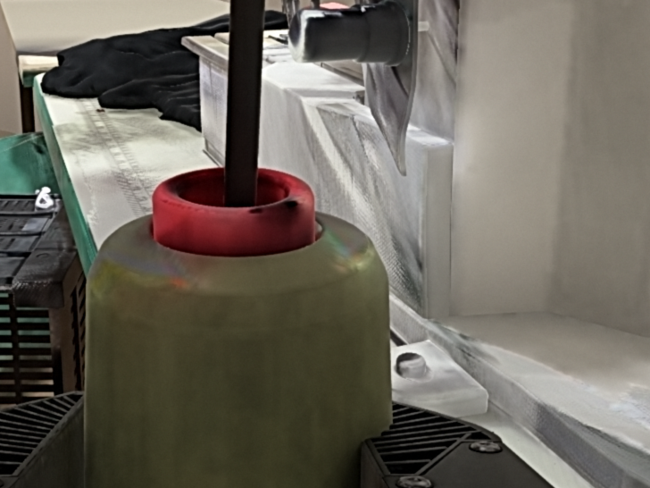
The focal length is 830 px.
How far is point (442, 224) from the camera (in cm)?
36.3
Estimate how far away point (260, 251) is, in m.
0.141
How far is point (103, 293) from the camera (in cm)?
14.1
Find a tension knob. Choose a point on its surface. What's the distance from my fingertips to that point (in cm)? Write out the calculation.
Where the fingertips would meet: pixel (240, 442), depth ~ 18.6 cm
Tension knob: pixel (361, 37), depth ~ 31.5 cm
Forward = object depth - fingertip depth = 31.5 - 18.6 = 12.9 cm
Right of the fingertips ~ 4.6 cm
Down from the fingertips ~ -10.6 cm
Straight-line distance = sqrt(forward**2 + right**2 + down**2) = sqrt(12.9**2 + 4.6**2 + (-10.6)**2) = 17.3 cm
